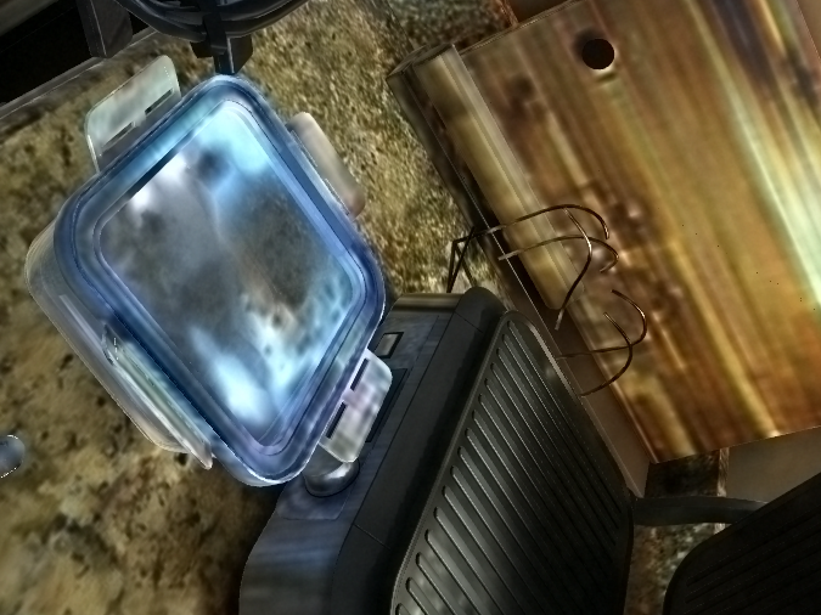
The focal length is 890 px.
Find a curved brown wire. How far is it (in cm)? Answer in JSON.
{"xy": [584, 236], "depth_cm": 70.5}
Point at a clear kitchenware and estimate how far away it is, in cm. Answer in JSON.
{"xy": [281, 310], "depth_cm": 47.1}
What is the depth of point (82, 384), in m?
0.433
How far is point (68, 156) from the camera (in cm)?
46.8
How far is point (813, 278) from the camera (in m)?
0.808
